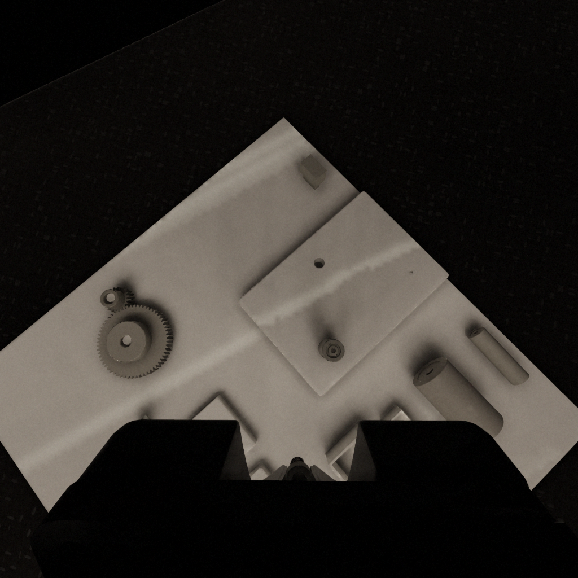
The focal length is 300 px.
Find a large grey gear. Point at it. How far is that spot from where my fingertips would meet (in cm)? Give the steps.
Where the fingertips would meet: pixel (297, 473), depth ≈ 14.2 cm
Large grey gear: pixel (158, 338), depth ≈ 25.3 cm
Forward = object depth - fingertip depth = 25.3 - 14.2 = 11.1 cm
Right of the fingertips ≈ -11.6 cm
Down from the fingertips ≈ -4.6 cm
Straight-line distance = √(forward² + right² + down²) = √(11.1² + (-11.6)² + (-4.6)²) = 16.7 cm
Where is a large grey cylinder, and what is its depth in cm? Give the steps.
Pixel: (444, 393)
Opposite edges: (443, 417), (474, 387)
Span in pixels = √((474 - 443)² + (417 - 387)²) = 43 px
Real span ≈ 3.3 cm
Depth = focal length · real span / span in pixels = 300 · 3.3 / 43 = 23.0 cm
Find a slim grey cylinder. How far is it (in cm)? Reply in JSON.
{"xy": [495, 355], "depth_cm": 23.9}
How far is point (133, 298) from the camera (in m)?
0.269
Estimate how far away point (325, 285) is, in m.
0.252
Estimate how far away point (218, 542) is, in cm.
3.6
